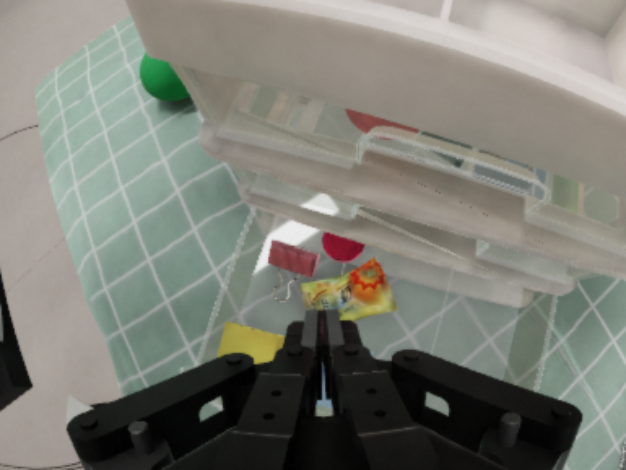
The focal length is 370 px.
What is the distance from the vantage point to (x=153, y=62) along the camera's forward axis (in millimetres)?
273

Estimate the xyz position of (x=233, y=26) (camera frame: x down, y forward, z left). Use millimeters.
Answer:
(-50, 78, 20)

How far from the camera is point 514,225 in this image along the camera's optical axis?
0.429 ft

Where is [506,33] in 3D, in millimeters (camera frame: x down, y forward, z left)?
(-59, 85, -55)

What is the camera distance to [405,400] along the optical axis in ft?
0.328

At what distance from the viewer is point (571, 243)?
4.96 inches

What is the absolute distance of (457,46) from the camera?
61mm

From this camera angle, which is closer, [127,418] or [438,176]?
[127,418]

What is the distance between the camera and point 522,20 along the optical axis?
8.7 cm

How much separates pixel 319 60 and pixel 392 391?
7.8 centimetres

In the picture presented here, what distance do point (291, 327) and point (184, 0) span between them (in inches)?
4.66

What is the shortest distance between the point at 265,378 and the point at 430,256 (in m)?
0.133

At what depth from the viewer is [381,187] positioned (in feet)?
0.460

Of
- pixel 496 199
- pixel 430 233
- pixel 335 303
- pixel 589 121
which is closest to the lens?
pixel 589 121

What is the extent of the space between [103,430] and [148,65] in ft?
0.978

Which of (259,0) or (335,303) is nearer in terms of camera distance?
(259,0)

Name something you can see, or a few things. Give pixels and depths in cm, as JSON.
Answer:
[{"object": "yellow candy packet", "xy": [352, 287], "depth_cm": 24.0}]

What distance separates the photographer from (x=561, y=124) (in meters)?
0.065
